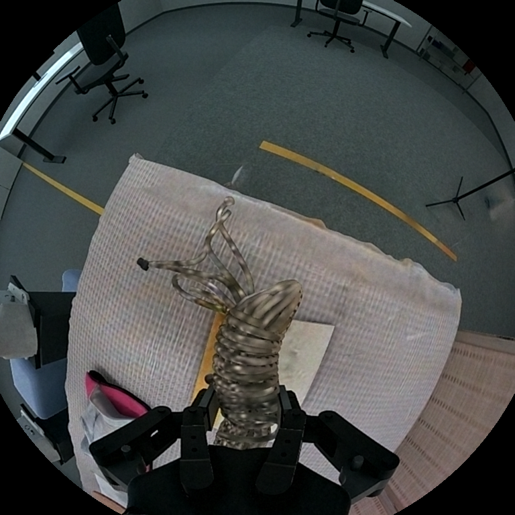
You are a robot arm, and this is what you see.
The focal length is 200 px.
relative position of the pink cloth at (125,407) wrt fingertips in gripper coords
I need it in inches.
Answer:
8.4 left, 5.1 down, 4.1 forward
